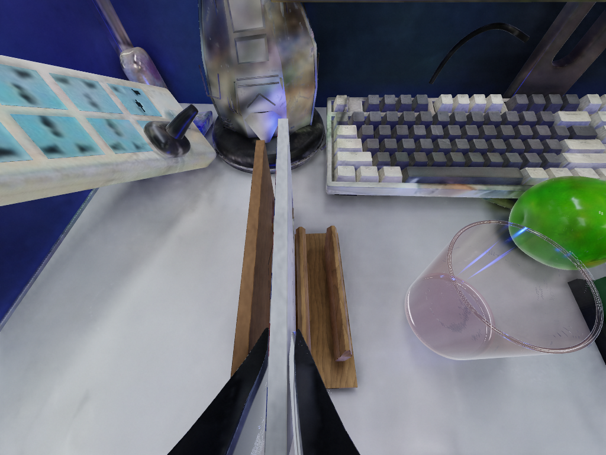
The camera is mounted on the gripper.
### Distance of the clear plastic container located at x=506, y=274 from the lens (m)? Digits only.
0.186

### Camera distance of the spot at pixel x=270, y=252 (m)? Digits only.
0.180

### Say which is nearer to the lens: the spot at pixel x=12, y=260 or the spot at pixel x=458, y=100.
spot at pixel x=12, y=260

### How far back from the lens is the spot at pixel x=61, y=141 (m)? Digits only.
0.162

